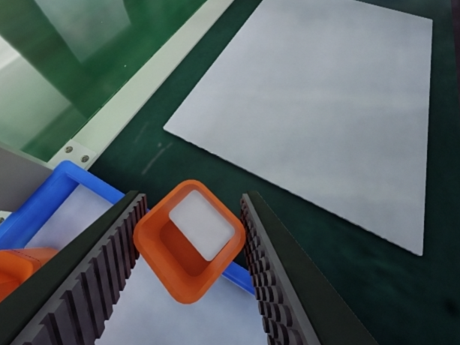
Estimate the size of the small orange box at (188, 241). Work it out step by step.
Physical size ~ 3.3 cm
Edges: (154, 207), (221, 274)
Size in the image = sqrt((221 - 154)**2 + (274 - 207)**2) = 95 px
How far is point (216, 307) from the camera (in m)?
0.130
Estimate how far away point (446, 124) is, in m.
0.210
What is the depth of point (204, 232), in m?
0.066
